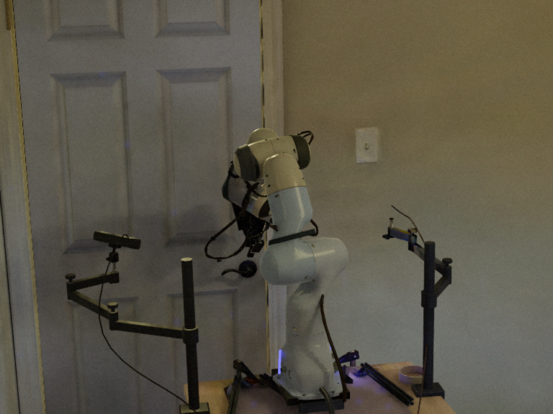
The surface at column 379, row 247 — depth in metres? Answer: about 3.72 m
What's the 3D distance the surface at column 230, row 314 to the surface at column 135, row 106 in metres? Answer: about 0.83 m
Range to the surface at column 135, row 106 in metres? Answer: about 3.42 m
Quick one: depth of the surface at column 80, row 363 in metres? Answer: about 3.62 m
